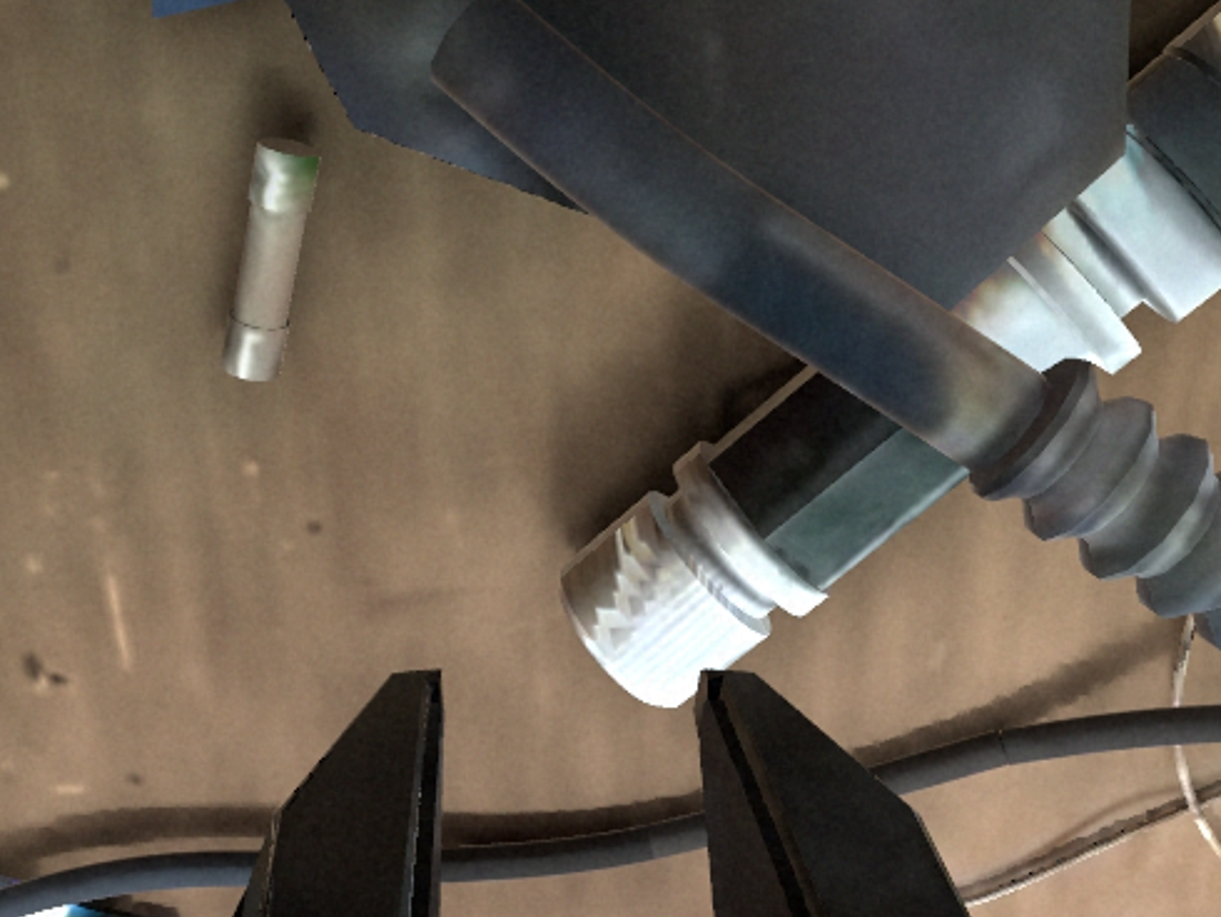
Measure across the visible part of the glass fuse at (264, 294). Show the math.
Actual size ≈ 2.0 cm
Opposite edges: (250, 380), (290, 139)
Apparent size = √((290 - 250)² + (380 - 139)²) = 244 px
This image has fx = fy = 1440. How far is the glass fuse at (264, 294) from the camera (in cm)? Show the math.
Depth = focal length × actual size / apparent size = 1440 × 2.0 / 244 = 11.8 cm
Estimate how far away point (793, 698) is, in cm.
14.2
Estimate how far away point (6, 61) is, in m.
0.115
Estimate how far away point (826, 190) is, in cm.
7.2
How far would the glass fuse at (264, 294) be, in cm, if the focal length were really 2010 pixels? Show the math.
Depth = focal length × actual size / apparent size = 2010 × 2.0 / 244 = 16.5 cm
